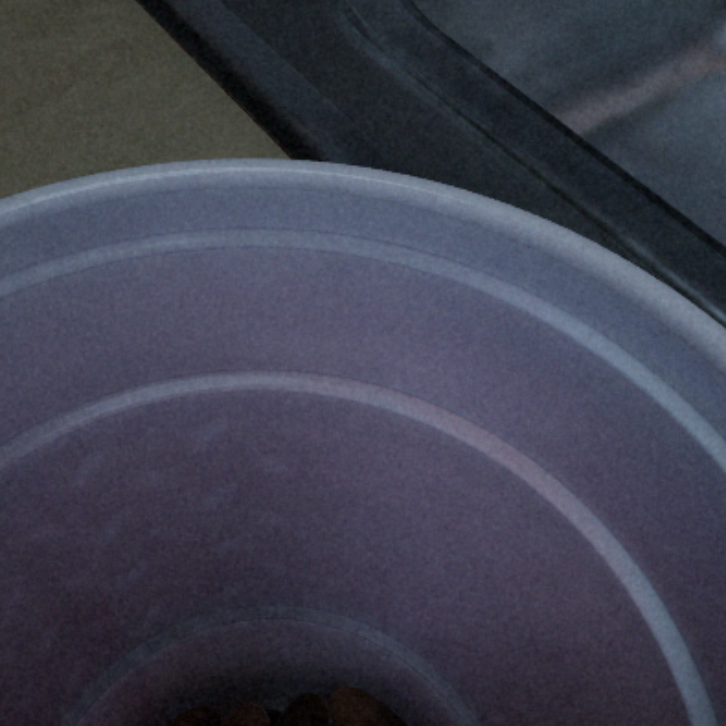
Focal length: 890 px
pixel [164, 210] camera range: 8.2 centimeters
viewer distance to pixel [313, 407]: 10.2 centimeters
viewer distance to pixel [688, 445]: 7.6 centimeters
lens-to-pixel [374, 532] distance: 11.9 centimeters
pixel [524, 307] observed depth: 8.3 centimeters
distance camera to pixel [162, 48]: 31.0 centimeters
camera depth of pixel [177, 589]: 12.9 centimeters
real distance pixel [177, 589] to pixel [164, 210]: 6.8 centimeters
